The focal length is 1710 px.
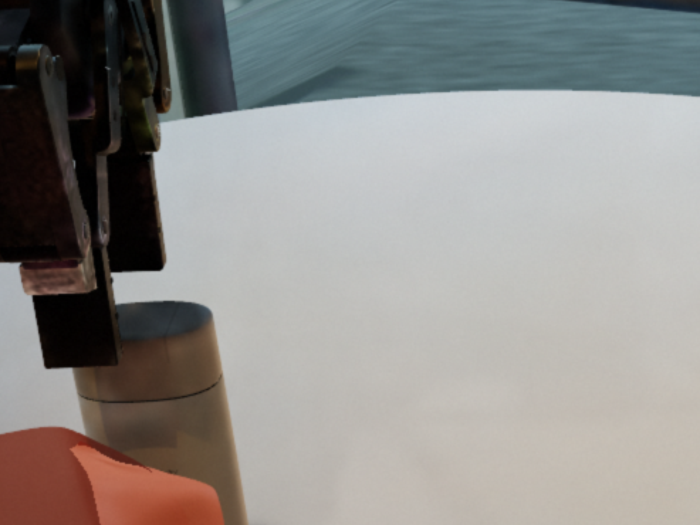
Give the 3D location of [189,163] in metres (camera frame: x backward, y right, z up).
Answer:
(-0.981, -0.090, 0.056)

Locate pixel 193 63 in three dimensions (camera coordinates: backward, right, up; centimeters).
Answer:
(-187.3, -16.8, 21.5)

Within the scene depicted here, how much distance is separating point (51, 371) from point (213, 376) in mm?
253

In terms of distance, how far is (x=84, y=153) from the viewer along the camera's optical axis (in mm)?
468

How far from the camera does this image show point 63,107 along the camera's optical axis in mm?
439

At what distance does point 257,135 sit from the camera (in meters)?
1.01

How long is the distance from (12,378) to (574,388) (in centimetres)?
24.9

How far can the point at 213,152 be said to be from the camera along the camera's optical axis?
0.99m

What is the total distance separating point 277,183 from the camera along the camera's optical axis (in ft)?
3.08

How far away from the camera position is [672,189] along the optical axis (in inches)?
34.45

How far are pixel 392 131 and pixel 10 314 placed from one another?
270mm

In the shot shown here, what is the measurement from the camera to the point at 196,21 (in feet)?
6.09

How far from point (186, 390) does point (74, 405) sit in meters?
0.22

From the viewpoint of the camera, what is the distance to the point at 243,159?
0.98 meters

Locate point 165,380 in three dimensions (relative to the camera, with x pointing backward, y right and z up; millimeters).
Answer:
(-524, -56, -36)

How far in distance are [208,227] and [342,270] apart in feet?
0.32

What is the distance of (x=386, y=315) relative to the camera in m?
0.78

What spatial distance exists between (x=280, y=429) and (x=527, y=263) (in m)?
0.17
